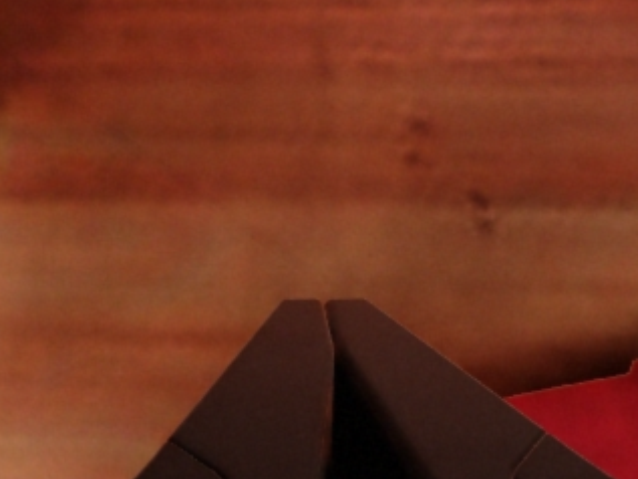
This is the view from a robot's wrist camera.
(1) Estimate the distance that separates the spot at 504,341 and the spot at 139,365. Report lengths in cm. Just the number.
Solution: 4.7
(2) Guess how far the spot at 570,224 is from the lens. Report lengths in cm. Just the number.
Solution: 14.0
(3) Can you tell how far the spot at 101,471 is from the camera (cm)? Just the number.
Solution: 14.5
(4) I want to know how far the spot at 397,379 is from the camera. Report lengths in cm. Just the number.
Solution: 8.7
(5) How far away does the spot at 242,304 sit from the point where this was shot (cm)? Just the number.
Solution: 14.4
(6) 10 centimetres: is the spot at 139,365 farther than that from the camera?
Solution: Yep
(7) Estimate the distance between the camera and the spot at 504,341. Report lengths in cm. Just the number.
Solution: 14.0
(8) Find the distance between the spot at 397,379 and the spot at 25,421. Report lengths in cm. Just the number.
Solution: 7.6
